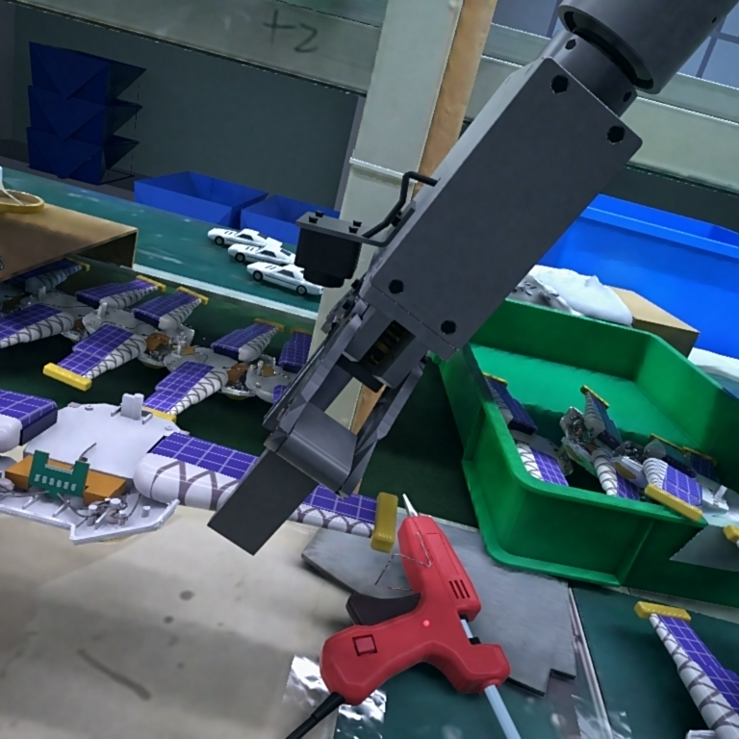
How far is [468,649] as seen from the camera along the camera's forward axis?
0.370 meters

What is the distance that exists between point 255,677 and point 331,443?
7.88 inches

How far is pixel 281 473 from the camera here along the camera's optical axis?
0.234 metres

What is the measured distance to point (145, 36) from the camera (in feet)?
2.490

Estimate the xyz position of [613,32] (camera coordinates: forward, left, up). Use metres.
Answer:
(0.201, -0.078, 0.108)

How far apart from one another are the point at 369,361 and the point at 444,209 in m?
0.071

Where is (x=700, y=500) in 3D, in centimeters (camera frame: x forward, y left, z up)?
(49.8, -26.2, -10.4)

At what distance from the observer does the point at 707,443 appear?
0.787m

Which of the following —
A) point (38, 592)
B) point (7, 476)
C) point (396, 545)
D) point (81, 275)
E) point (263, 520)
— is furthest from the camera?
point (81, 275)

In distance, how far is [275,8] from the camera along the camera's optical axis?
402 millimetres

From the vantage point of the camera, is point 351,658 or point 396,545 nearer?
point 351,658

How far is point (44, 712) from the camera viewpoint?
0.300 m

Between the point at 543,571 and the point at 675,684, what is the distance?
10.9 centimetres

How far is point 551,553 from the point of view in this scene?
19.08 inches

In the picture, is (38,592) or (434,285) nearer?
(434,285)

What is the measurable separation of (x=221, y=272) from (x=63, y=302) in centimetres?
32.9

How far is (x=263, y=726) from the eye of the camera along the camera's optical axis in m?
0.321

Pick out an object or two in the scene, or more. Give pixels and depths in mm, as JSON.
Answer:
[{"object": "brown cardboard box", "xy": [25, 246], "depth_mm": 719}, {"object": "red glue gun", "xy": [415, 638], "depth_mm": 368}]
